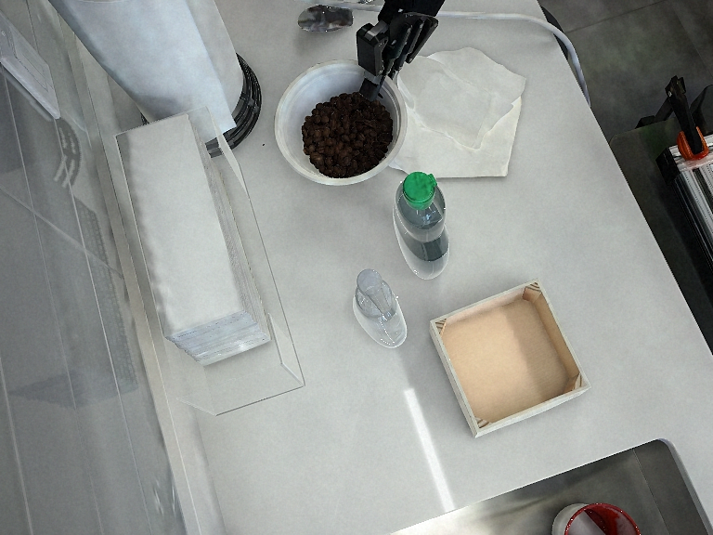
Q: Camera distance of the wooden box at (512, 332)?
a: 87.1 cm
b: 148.4 cm
A: a
Q: Estimate how far from the lens pixel (351, 363) is.
a: 158.6 cm
b: 87.9 cm
A: b
Q: At what distance from the camera does pixel (383, 513) appear?
a: 82.7 cm
b: 173.1 cm
c: 362.0 cm
d: 757.2 cm
A: a
Q: Length of the straight line joining the white cable at (550, 25) and the wooden box at (512, 332)?
a: 9.3 cm
b: 40.8 cm
c: 19.5 cm
A: b
Q: Does the clear bottle at (391, 323) lie beyond 30 cm of the camera?
a: No
b: Yes
A: b
Q: what is distance of pixel (630, 423) to the camera
a: 206.1 cm
b: 323.5 cm
c: 83.6 cm
d: 131.3 cm
A: c
